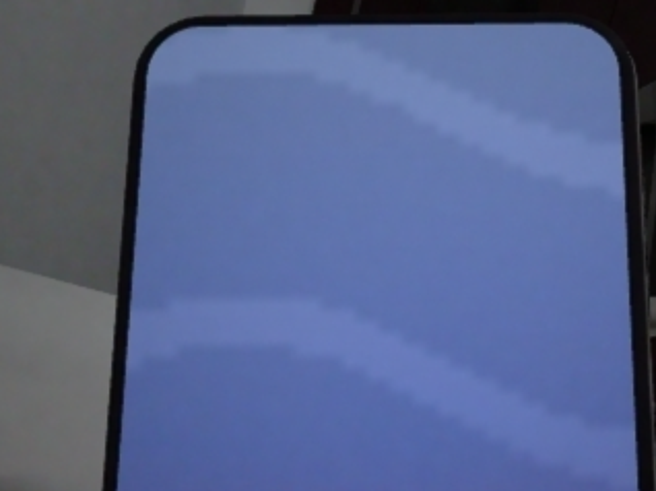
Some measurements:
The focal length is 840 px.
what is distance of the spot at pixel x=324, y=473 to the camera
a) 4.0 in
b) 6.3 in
a)
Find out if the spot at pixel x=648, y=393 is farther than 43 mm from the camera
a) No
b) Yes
b)
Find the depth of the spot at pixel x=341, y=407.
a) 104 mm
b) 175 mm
a)
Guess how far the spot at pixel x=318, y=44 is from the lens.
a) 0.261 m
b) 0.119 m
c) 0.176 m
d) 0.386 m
b)
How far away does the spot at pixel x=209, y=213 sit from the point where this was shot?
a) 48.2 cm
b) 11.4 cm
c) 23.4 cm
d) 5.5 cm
b)
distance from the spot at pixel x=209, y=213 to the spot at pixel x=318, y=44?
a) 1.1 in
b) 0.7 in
a)
